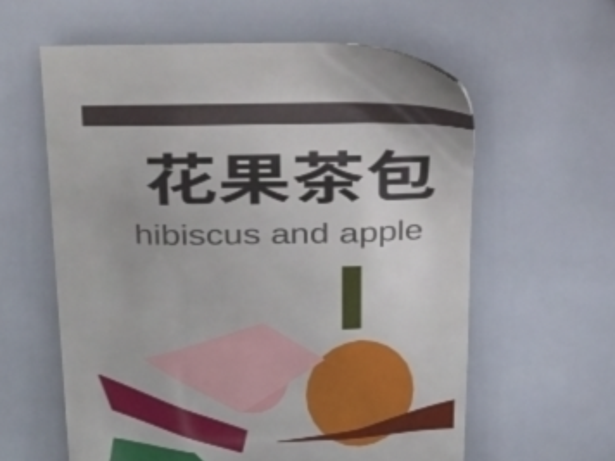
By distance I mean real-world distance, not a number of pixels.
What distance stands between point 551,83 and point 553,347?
4.5cm

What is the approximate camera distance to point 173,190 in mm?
143

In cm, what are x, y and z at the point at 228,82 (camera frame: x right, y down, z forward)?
(-1.3, -2.4, 14.3)

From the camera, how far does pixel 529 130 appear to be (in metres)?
0.148

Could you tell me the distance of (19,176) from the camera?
5.86 inches

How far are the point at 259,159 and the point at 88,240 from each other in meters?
0.032

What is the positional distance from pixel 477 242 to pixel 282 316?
0.036 metres

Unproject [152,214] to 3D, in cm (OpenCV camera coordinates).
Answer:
(-2.5, -0.2, 14.4)

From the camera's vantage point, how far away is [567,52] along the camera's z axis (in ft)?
0.480

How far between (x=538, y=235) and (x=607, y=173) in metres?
0.015

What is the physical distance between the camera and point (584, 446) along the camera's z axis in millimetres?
158

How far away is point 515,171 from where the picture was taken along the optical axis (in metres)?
0.150

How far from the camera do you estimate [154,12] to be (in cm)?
14.5

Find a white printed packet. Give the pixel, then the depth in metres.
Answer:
(244, 228), 0.144 metres

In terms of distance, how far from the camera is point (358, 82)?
14.2 centimetres
